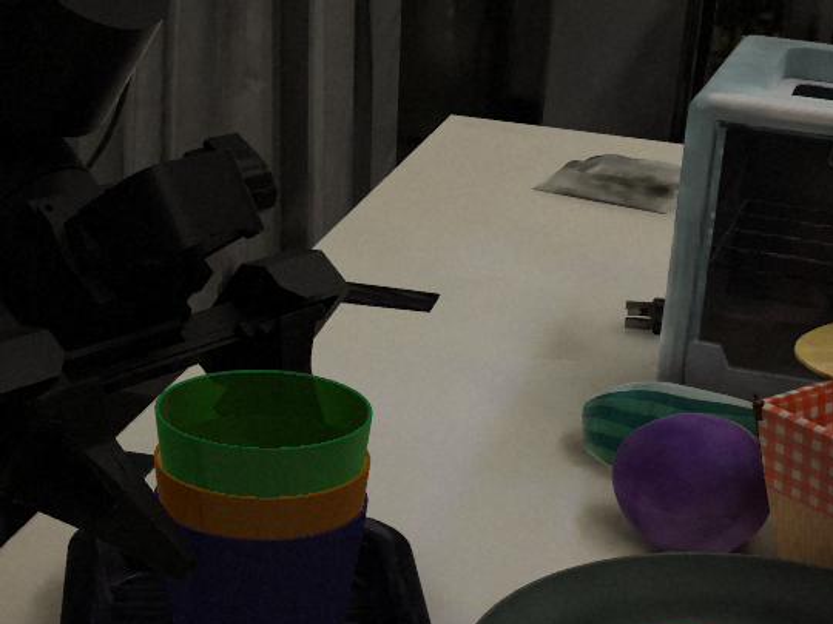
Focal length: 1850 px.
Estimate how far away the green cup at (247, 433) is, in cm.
64.6
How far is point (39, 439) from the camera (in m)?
0.64
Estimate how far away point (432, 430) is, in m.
1.04
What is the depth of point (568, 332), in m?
1.21
